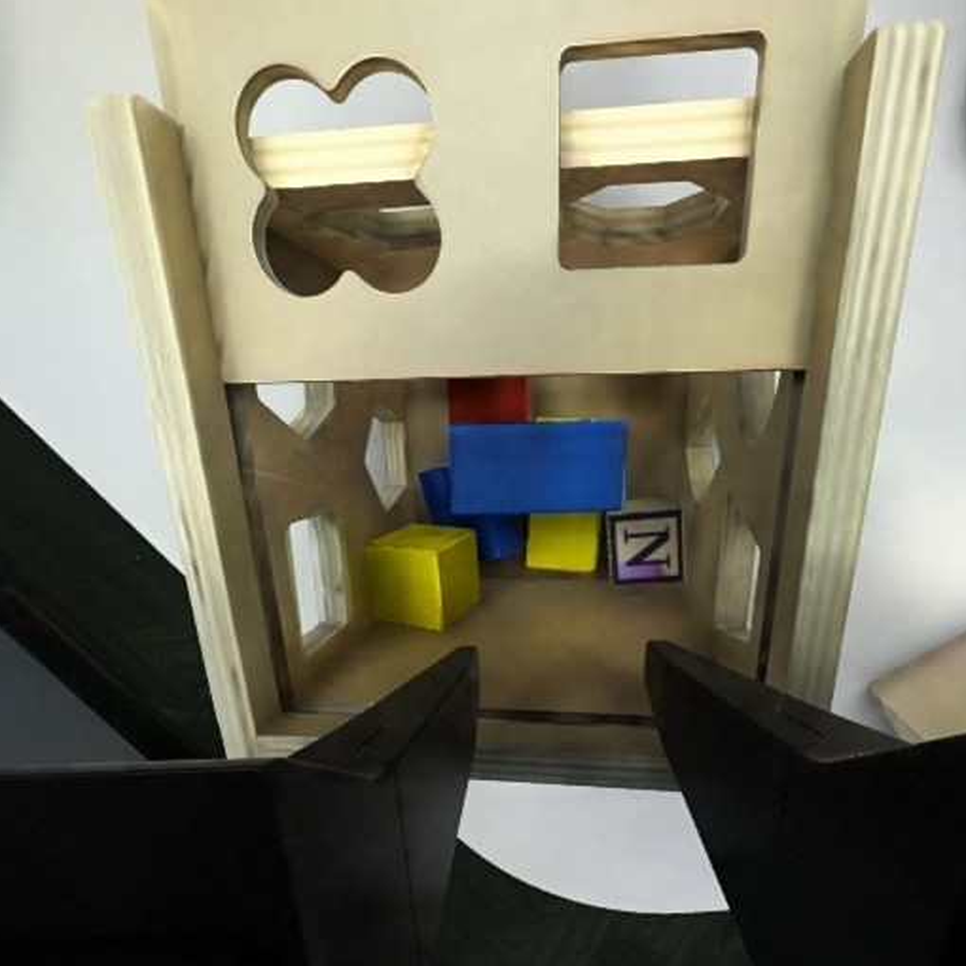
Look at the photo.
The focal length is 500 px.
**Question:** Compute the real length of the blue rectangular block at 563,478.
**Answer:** 5.8 centimeters

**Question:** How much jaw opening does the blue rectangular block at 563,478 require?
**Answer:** 2.9 centimeters

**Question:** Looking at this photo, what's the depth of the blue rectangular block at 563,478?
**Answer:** 16.3 centimeters

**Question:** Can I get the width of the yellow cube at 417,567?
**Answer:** 4.0 centimeters

